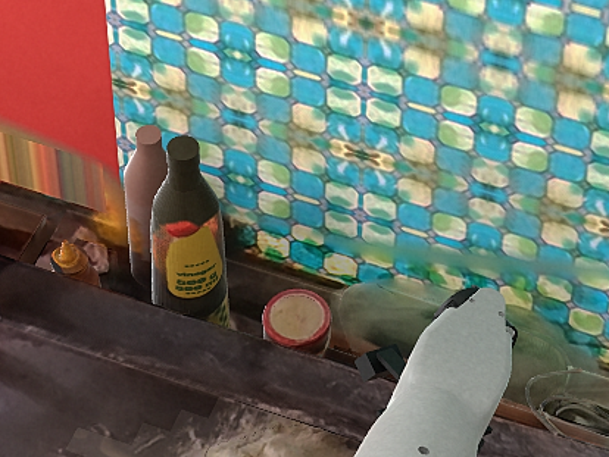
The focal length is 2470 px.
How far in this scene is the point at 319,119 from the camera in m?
2.59

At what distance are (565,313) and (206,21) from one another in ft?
1.67

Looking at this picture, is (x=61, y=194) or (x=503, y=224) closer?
(x=503, y=224)

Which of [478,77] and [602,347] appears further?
[602,347]

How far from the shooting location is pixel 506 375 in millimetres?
2272

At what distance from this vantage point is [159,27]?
257.4 centimetres

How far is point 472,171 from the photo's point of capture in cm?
255.8

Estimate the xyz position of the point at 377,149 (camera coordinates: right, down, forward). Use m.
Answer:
(0.076, -0.083, 2.589)

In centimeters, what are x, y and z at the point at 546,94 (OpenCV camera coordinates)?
(23.7, -13.1, 243.0)

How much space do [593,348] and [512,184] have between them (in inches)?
10.04

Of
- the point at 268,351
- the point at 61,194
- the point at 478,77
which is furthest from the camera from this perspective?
the point at 61,194

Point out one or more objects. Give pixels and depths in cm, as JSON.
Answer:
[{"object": "dark bottle", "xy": [174, 229], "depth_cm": 255.1}, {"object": "red rimmed jar", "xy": [303, 312], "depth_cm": 264.7}]

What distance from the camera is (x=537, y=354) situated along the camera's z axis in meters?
2.68

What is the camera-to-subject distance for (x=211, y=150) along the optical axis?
8.849 ft

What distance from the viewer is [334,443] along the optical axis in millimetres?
2680

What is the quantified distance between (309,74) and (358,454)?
523 mm

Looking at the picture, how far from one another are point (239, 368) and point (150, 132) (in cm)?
27.4

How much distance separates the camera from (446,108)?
2500 mm
